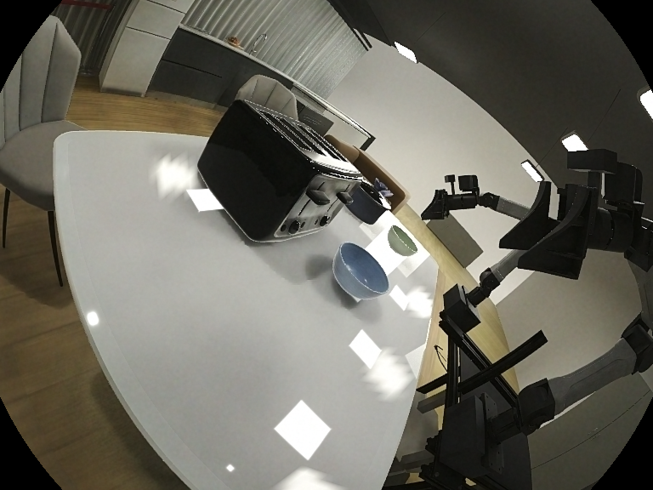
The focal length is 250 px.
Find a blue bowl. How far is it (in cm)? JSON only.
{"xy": [361, 266], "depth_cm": 55.1}
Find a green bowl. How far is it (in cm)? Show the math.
Location: (397, 242)
Endpoints: (388, 231), (412, 255)
Span in pixels = sqrt((412 - 388)**2 + (255 - 231)**2) = 34 px
Real span ~ 11.6 cm
Distance from the camera = focal length * real span / span in pixels = 250 * 11.6 / 34 = 85.3 cm
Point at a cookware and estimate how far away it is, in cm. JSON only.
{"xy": [370, 191], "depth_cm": 80.4}
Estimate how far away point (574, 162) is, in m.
0.199
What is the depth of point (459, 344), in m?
0.807
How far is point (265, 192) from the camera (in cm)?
36.7
